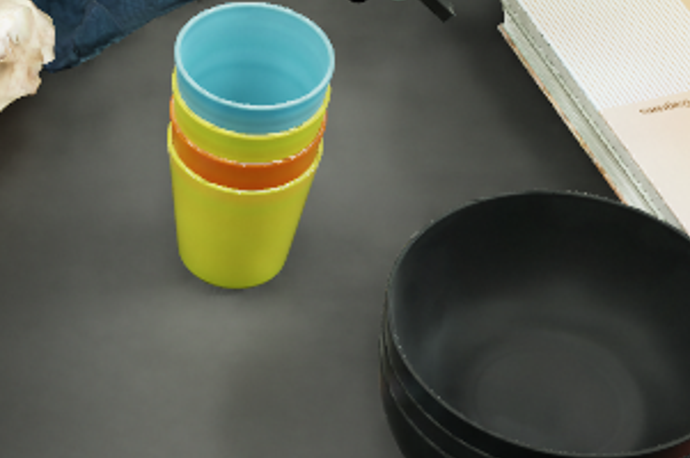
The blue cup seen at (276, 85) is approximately 8 centimetres in width.
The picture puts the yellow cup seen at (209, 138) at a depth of 139 centimetres.
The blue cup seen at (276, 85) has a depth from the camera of 144 centimetres.
